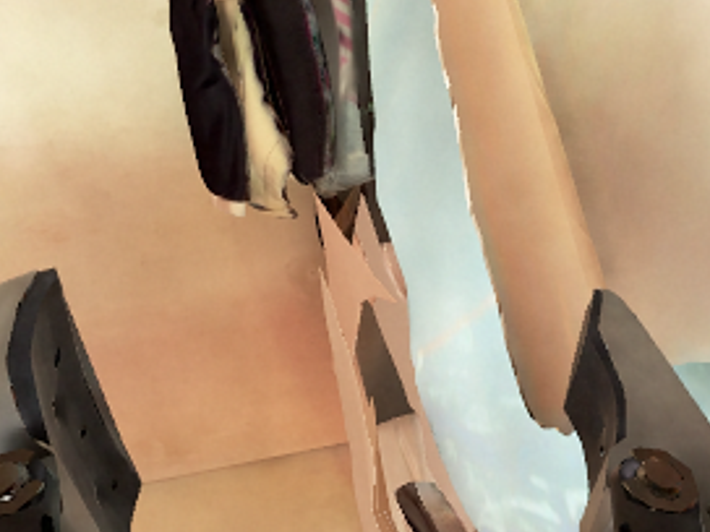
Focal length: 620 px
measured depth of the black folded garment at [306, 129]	53.1 cm
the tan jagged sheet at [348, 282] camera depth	60.2 cm
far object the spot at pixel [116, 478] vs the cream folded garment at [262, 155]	the cream folded garment at [262, 155]
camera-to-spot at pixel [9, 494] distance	7.1 cm
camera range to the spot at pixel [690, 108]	20.2 cm
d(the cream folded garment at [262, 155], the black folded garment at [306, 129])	6.9 cm
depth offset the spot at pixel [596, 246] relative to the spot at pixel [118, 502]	14.0 cm
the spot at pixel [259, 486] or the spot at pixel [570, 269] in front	the spot at pixel [570, 269]
